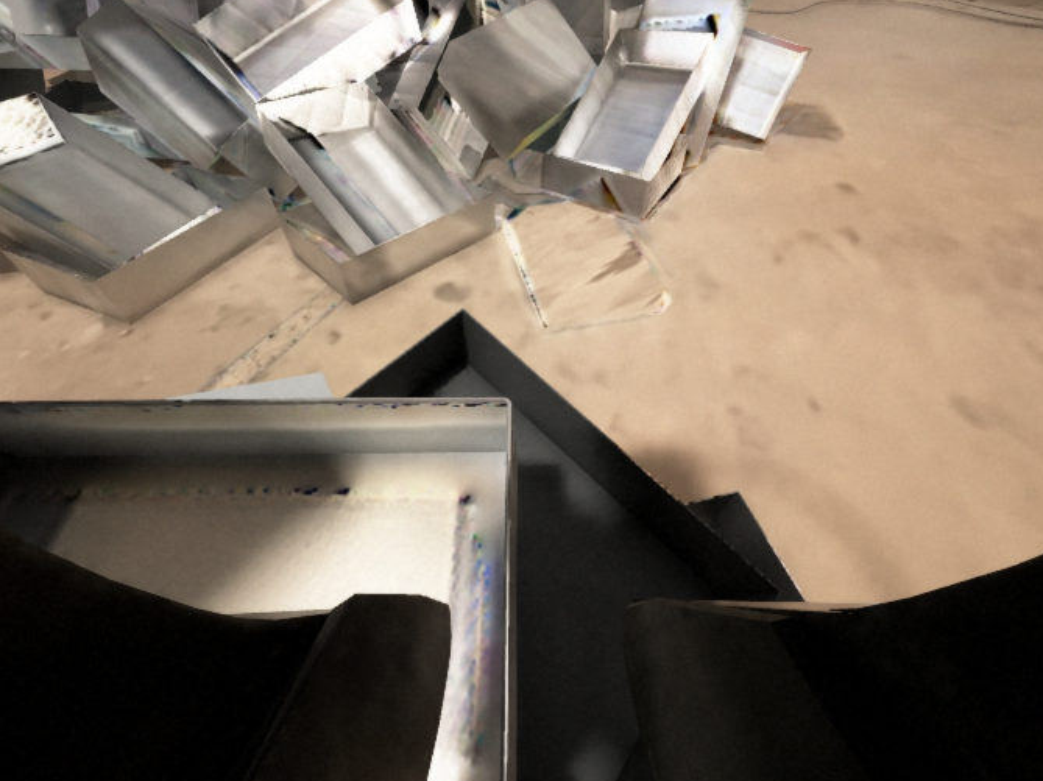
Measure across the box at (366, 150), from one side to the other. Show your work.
Actual size ≈ 13.9 cm
Edge pixels: (310, 198), (400, 123)
Size in the image = √((400 − 310)² + (198 − 123)²) = 117 px
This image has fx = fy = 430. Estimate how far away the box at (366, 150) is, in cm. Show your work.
Depth = focal length × actual size ÷ size in the image = 430 × 13.9 ÷ 117 = 51.1 cm
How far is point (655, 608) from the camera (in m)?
0.062
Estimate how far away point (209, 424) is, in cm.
14.4
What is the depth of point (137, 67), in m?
0.415
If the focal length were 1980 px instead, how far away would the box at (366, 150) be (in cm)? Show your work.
Depth = focal length × actual size ÷ size in the image = 1980 × 13.9 ÷ 117 = 235.2 cm
